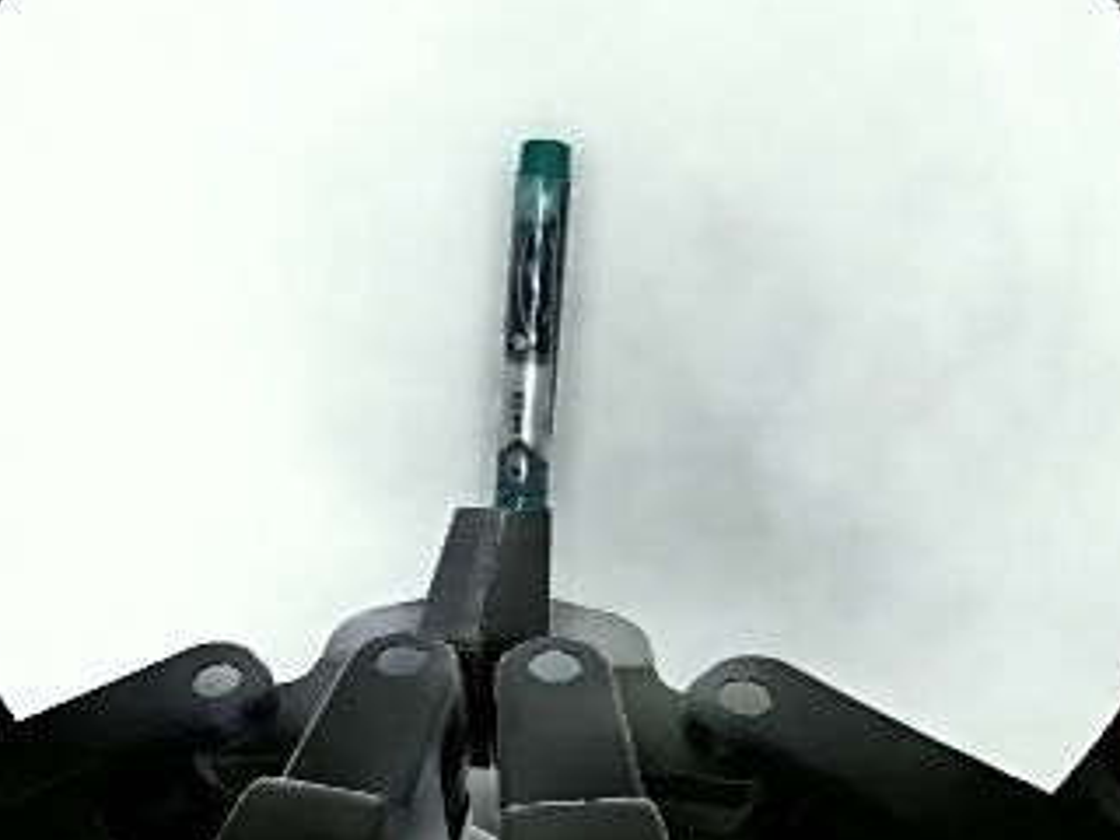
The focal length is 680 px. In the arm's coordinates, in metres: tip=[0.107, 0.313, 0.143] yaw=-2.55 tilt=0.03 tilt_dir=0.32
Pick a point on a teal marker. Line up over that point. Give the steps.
Teal marker: pixel (537, 201)
Spot straight below the gripper: (534, 426)
Offset right in the image ≈ 0.001 m
Offset up in the image ≈ 0.059 m
Image right, in the arm's axes = (cos(yaw), sin(yaw)) = (cos(-2.55), sin(-2.55)) = (-0.830, -0.558)
Image up, in the arm's axes = (-sin(yaw), cos(yaw)) = (0.558, -0.830)
Move = offset right × image right + offset up × image up = 0.001 × (-0.830, -0.558) + 0.059 × (0.558, -0.830) = (0.032, -0.050) m
New position = tip + move = (0.107, 0.313) + (0.032, -0.050) = (0.139, 0.263) m
Length of the move = √(0.032² + (-0.050)²) = 0.059 m
Lined up to begin with (within 0.02 m)? 0.059 ≥ 0.02, so no
